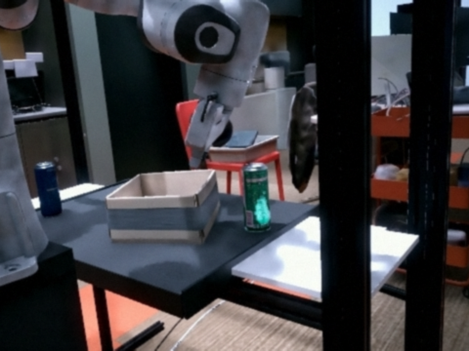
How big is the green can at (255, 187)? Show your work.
Real size ≈ 14.1 cm
Edge pixels: (254, 162), (257, 233)
Size in the image = sqrt((257 - 254)^2 + (233 - 162)^2) = 71 px
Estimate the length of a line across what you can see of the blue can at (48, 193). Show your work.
Real size ≈ 13.9 cm
Edge pixels: (43, 163), (52, 217)
Size in the image = sqrt((52 - 43)^2 + (217 - 163)^2) = 55 px
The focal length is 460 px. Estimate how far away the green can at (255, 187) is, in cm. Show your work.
Distance from the camera = focal length * real size / size in the image = 460 * 14.1 / 71 = 91.4 cm
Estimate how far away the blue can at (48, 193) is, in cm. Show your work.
Distance from the camera = focal length * real size / size in the image = 460 * 13.9 / 55 = 116.3 cm
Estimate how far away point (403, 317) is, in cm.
180.2
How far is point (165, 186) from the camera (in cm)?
109.9
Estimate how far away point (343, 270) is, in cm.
64.4
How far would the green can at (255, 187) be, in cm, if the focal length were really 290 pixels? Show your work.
Distance from the camera = focal length * real size / size in the image = 290 * 14.1 / 71 = 57.6 cm
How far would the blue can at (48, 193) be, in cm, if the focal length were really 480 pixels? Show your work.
Distance from the camera = focal length * real size / size in the image = 480 * 13.9 / 55 = 121.3 cm
